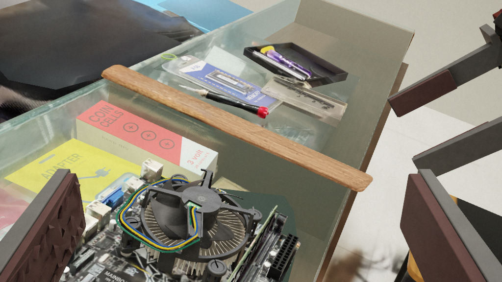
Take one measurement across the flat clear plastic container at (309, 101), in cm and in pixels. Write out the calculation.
Real size ~ 13.0 cm
Endpoints: (266, 83), (342, 115)
Size in the image = sqrt((342 - 266)**2 + (115 - 83)**2) = 82 px
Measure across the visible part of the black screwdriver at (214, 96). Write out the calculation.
Real size ~ 12.6 cm
Endpoints: (181, 85), (267, 113)
Size in the image = sqrt((267 - 181)**2 + (113 - 85)**2) = 90 px
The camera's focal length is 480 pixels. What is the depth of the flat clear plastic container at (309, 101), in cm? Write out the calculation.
Depth = focal length * real size / size in the image = 480 * 13.0 / 82 = 76.1 cm
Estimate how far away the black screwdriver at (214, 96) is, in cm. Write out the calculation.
Depth = focal length * real size / size in the image = 480 * 12.6 / 90 = 67.2 cm
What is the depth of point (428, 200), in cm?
12.4
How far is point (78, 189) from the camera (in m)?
0.136
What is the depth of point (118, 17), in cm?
93.0
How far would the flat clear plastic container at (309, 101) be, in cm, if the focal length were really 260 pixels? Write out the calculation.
Depth = focal length * real size / size in the image = 260 * 13.0 / 82 = 41.2 cm
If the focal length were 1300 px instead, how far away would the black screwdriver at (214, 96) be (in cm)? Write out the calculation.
Depth = focal length * real size / size in the image = 1300 * 12.6 / 90 = 182.0 cm
